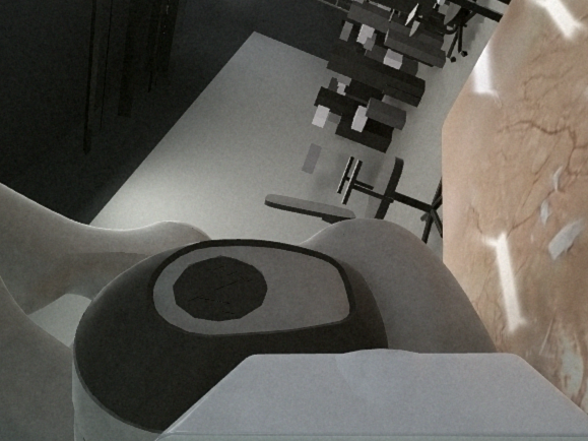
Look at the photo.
> For this image, determine the depth of the spot at pixel (x=89, y=362). Give it in cm.
Around 18 cm.
> how far away is the spot at pixel (x=128, y=406) from the camera in this shot
Give it in cm.
The depth is 17 cm.
> Report the depth value at the spot at pixel (x=149, y=311). Give it in cm.
It's about 18 cm away.
> how far between the spot at pixel (x=112, y=368) and the spot at pixel (x=149, y=311)
Give it in cm.
2 cm
> From the camera's point of view, is the spot at pixel (x=394, y=258) or the spot at pixel (x=112, y=368) farther away?
The spot at pixel (x=394, y=258) is deeper.
